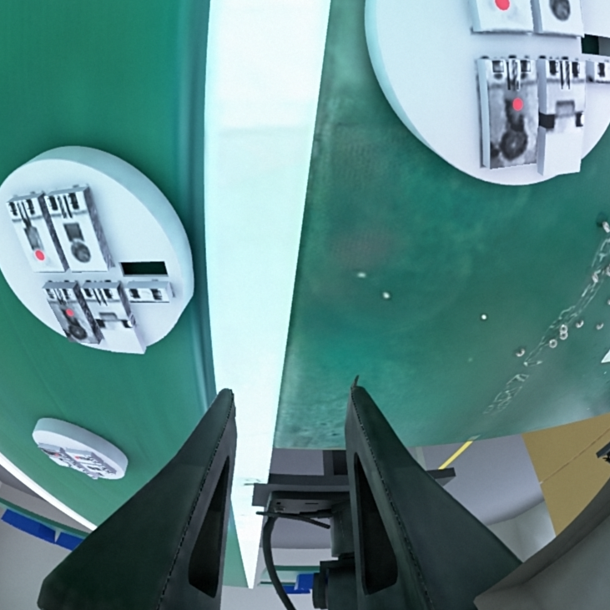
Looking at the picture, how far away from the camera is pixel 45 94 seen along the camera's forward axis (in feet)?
0.301

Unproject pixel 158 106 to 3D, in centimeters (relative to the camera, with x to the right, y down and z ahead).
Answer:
(-5.3, -7.1, 10.2)

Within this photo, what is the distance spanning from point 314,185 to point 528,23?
0.095 meters

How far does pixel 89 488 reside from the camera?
414 mm

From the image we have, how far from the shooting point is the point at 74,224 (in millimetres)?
110

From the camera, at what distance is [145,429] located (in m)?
0.255

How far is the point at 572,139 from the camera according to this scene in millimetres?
88

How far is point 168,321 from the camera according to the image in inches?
5.92

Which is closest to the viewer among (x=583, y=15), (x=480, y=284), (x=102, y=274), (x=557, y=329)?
(x=583, y=15)

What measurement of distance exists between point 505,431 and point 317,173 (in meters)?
0.292

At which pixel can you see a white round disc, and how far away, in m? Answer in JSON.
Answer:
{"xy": [70, 191], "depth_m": 0.102}

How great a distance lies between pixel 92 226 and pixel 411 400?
0.680 feet

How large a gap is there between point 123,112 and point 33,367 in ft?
0.701

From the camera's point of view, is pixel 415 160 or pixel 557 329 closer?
pixel 415 160

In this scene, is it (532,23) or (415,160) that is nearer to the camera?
(532,23)

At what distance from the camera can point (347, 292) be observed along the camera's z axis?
15.6 centimetres

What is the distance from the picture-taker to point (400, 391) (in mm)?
211

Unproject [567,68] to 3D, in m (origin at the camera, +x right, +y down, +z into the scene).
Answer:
(0.088, -0.074, 0.071)
